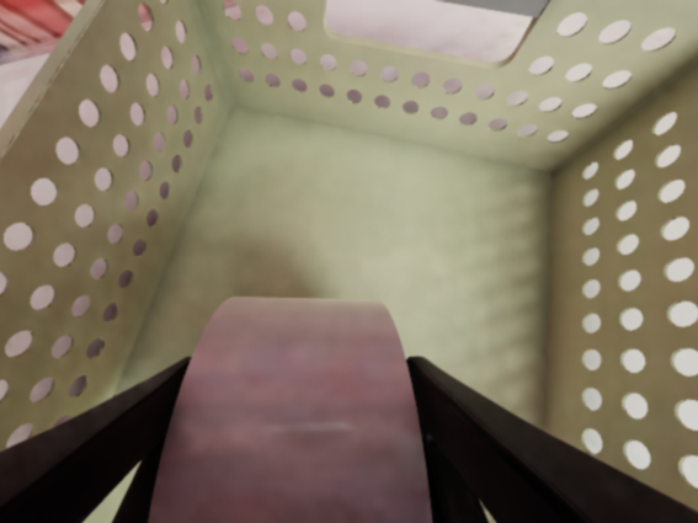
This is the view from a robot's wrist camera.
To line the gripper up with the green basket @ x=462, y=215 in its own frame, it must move 1.9 cm up.
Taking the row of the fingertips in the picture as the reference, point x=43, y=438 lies below it.
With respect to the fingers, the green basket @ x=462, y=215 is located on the right.
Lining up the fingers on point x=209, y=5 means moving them 4.3 cm left and 11.1 cm up.
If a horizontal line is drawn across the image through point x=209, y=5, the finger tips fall below it.
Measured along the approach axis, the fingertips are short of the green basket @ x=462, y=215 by 10.2 cm.
